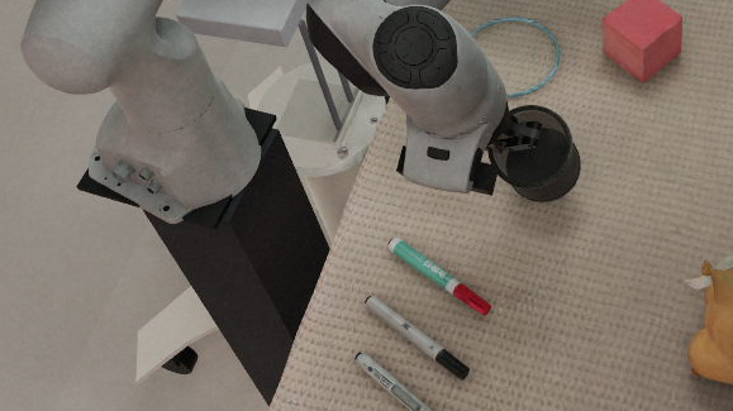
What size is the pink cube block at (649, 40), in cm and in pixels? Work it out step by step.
True size: about 9.9 cm
Opposite edges: (612, 11), (673, 59)
Size in the image = sqrt((673 - 612)^2 + (59 - 11)^2) = 78 px
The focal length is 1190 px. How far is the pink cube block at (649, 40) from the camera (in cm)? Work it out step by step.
Depth = focal length * true size / size in the image = 1190 * 9.9 / 78 = 151.0 cm
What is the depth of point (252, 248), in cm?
150.1
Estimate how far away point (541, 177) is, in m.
1.33
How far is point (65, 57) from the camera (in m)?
1.14
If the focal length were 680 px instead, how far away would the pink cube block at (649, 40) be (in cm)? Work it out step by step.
Depth = focal length * true size / size in the image = 680 * 9.9 / 78 = 86.3 cm
